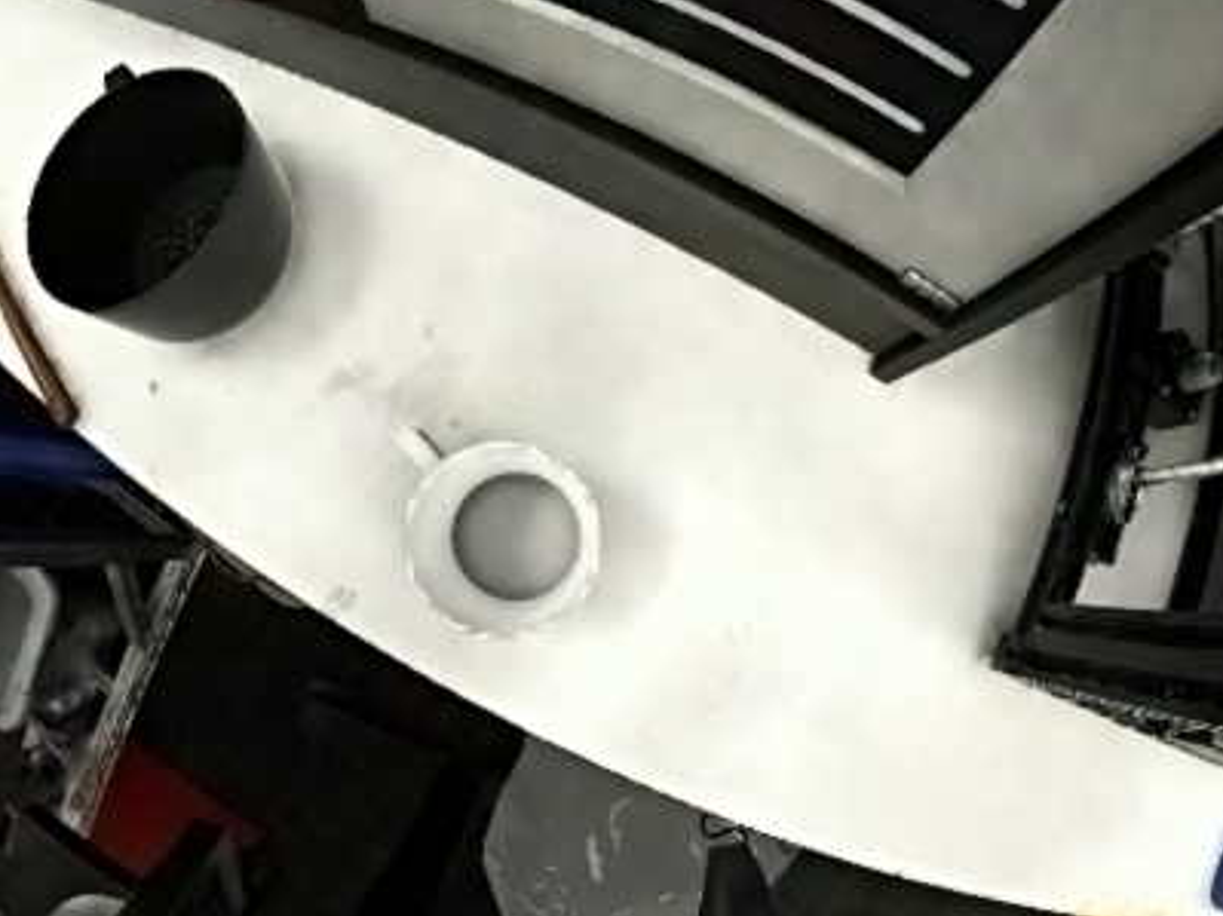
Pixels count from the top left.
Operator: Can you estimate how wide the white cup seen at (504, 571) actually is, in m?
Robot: Around 0.068 m
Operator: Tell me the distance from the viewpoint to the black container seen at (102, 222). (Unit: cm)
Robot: Around 31.9 cm
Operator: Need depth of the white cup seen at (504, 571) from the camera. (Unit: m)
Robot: Around 0.300 m
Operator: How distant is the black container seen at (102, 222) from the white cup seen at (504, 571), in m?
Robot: Around 0.288 m
